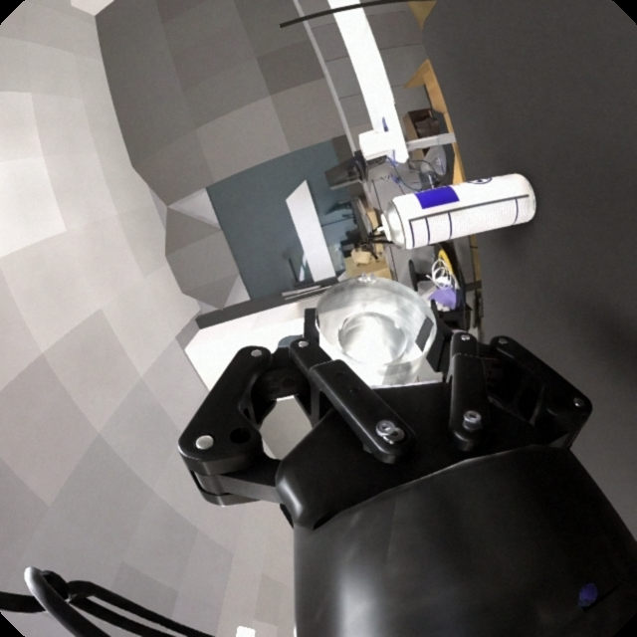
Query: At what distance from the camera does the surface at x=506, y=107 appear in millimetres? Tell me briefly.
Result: Estimated at 230 mm.
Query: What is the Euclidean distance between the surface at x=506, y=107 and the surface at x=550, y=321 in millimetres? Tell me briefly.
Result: Best guess: 261 mm.
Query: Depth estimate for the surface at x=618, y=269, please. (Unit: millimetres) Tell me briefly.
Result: I'd estimate 155 mm.
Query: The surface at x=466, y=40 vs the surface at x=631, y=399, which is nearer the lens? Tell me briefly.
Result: The surface at x=631, y=399 is closest.
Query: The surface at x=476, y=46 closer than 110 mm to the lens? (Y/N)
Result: N
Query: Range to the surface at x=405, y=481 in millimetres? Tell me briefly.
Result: Somewhere near 63 mm.
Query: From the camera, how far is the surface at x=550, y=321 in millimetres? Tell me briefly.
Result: I'd estimate 292 mm.
